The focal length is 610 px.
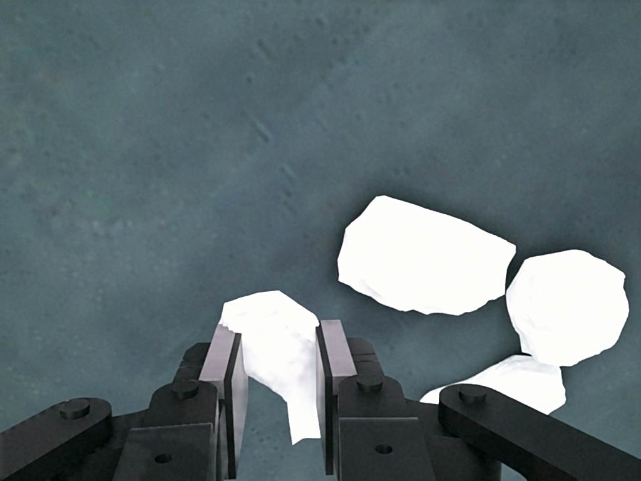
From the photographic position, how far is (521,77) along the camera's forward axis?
175 millimetres

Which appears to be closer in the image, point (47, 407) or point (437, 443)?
point (437, 443)

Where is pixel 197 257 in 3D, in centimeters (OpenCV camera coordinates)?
(-4.0, 0.6, 19.7)

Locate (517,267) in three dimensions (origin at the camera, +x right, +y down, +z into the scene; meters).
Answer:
(0.066, 0.009, 0.206)

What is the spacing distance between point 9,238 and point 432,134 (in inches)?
5.24

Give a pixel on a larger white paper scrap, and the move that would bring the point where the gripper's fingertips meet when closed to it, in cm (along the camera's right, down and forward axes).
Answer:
[402,241], offset (3.4, -3.2, 2.8)

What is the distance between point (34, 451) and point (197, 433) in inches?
1.07

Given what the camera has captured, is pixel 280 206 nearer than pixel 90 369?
Yes

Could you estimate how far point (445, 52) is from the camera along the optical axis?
6.70 inches

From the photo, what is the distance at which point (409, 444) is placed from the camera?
0.283 feet

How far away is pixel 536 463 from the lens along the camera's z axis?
92 millimetres

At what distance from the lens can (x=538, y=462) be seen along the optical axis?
92mm

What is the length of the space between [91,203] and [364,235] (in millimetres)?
83

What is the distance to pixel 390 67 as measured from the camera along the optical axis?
17.1 cm

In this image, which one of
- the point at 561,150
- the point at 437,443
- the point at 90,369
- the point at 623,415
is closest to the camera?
the point at 437,443

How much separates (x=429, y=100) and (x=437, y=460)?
10.5 cm

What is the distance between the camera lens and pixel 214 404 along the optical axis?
11.0 centimetres

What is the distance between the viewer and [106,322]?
0.206 metres
